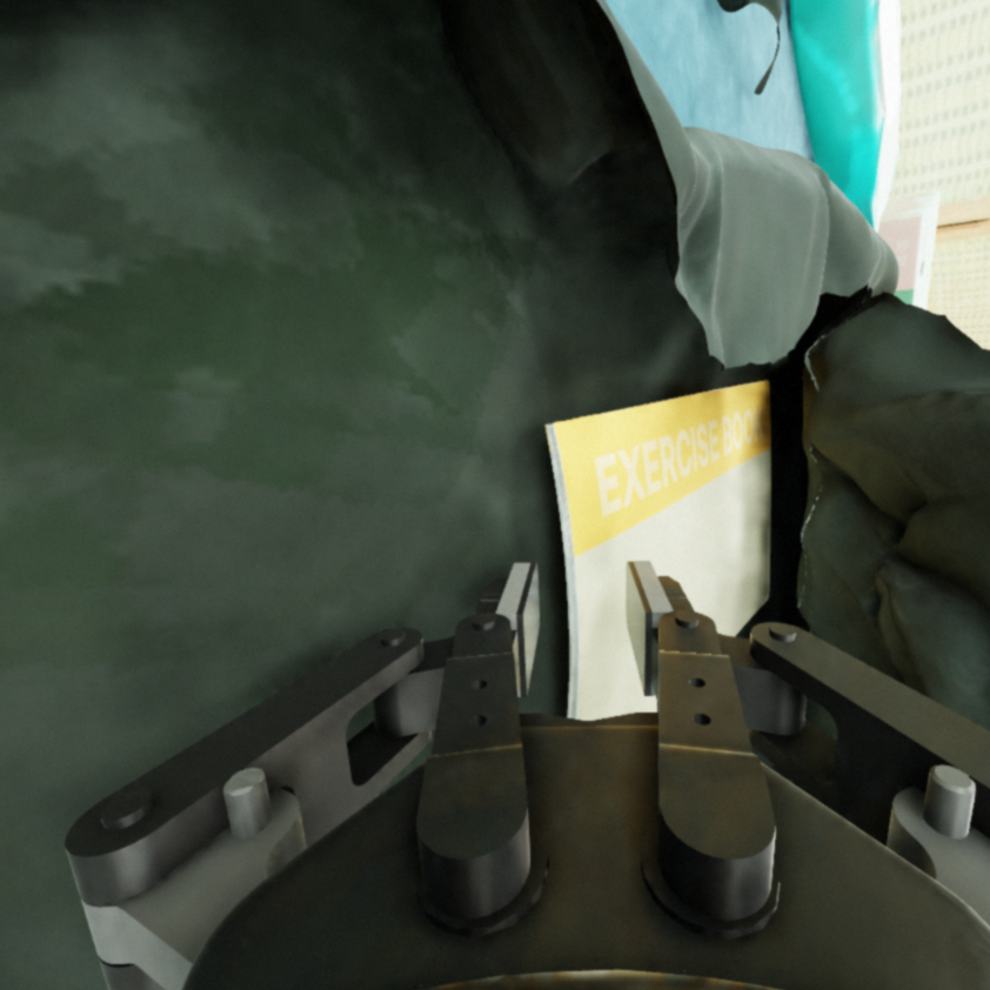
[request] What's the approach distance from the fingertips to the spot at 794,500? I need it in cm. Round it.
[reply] Roughly 22 centimetres ahead of the tips.
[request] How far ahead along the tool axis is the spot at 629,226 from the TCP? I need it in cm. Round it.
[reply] Estimated 6 centimetres.
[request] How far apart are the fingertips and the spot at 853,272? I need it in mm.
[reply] The gap is 186 millimetres.
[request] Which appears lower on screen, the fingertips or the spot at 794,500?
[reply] In the picture, the fingertips appear lower than the spot at 794,500.
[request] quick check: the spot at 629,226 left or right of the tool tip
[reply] For the spot at 629,226, it's right.
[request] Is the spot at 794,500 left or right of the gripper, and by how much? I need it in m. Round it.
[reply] From here, 0.16 metres to the right.
